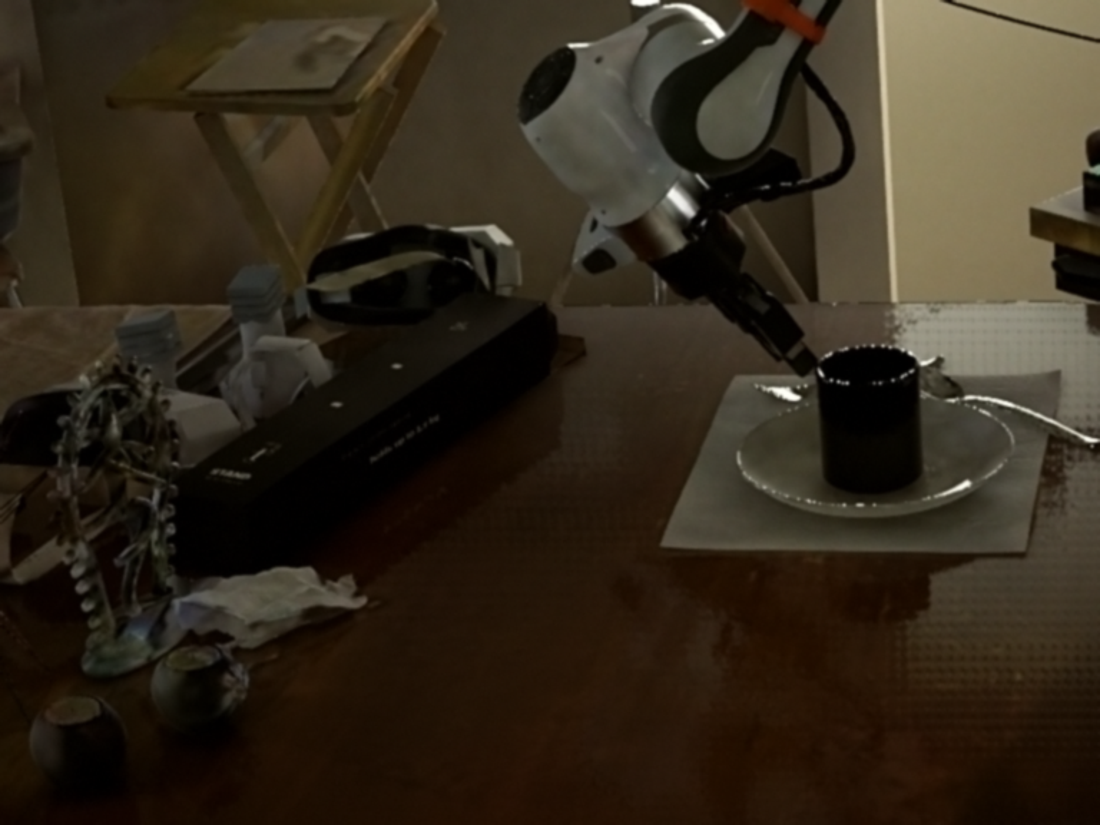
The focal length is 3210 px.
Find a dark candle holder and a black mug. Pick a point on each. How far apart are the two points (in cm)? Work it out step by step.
Dark candle holder: at (73, 768), depth ~ 217.8 cm
Black mug: at (883, 443), depth ~ 250.1 cm
Difference in the image plane ~ 62.2 cm
Depth difference = 250.1 - 217.8 = 32.3 cm
Distance = sqrt(difference in the image plane**2 + depth difference**2) = sqrt(62.2**2 + 32.3**2) = 70.1 cm
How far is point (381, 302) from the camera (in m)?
2.942
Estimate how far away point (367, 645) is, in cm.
237.4
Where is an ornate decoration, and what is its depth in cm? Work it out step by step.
Position in the image: (148, 628)
Opposite edges: (109, 372), (123, 672)
Size in the image = sqrt((123 - 109)**2 + (672 - 372)**2) = 300 px
True size ~ 22.3 cm
Distance = focal length * true size / size in the image = 3210 * 22.3 / 300 = 238.6 cm
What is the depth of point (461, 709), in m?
2.267
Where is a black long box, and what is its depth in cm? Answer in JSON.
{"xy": [483, 341], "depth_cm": 273.6}
